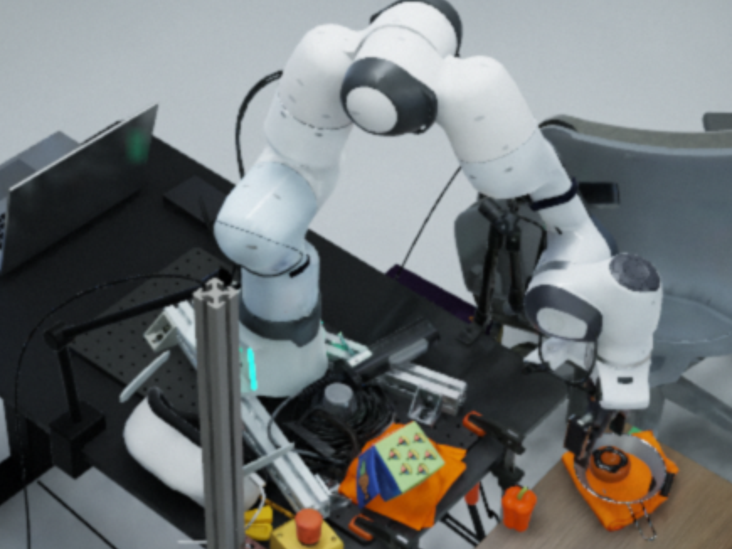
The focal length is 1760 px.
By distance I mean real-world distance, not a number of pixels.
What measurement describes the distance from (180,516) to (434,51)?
790mm

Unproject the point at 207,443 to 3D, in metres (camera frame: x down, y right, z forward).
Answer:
(0.217, -0.203, 2.266)

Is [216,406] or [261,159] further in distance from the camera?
[261,159]

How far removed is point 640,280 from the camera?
2.265m

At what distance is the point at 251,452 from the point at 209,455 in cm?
28.7

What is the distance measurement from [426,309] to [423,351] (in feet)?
0.599

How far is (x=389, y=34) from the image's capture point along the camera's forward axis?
2.159 metres

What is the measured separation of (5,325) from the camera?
2.782 m

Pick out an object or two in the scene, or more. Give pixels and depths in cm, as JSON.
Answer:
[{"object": "bell pepper", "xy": [520, 504], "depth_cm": 248.5}, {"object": "colourful box", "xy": [396, 474], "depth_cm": 245.6}, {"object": "coiled black cable", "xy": [302, 437], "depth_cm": 255.0}, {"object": "laptop", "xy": [2, 201], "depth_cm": 298.0}]

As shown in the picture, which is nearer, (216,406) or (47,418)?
(216,406)

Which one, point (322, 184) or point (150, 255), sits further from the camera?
point (150, 255)

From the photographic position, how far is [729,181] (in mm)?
2746

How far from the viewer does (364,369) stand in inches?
103.50

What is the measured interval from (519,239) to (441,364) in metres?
0.234

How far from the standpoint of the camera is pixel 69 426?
2584 millimetres

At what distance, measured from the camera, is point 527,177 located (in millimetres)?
2198

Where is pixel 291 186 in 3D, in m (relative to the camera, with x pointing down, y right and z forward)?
(-0.119, -0.100, 2.381)

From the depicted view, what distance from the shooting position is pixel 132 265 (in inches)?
114.02
